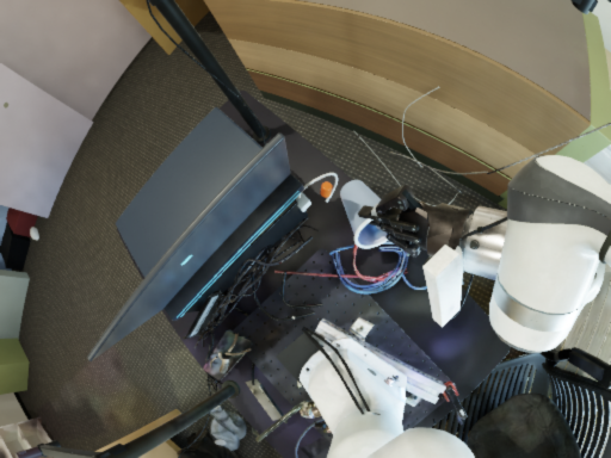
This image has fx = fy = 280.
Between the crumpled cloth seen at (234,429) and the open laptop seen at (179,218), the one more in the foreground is the open laptop.
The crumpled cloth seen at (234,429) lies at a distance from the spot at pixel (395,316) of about 1203 millimeters.
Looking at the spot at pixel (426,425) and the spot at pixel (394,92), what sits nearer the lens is the spot at pixel (426,425).
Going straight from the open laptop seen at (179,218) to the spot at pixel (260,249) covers 191 millimeters.
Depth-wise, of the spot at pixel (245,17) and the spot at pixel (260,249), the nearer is the spot at pixel (260,249).
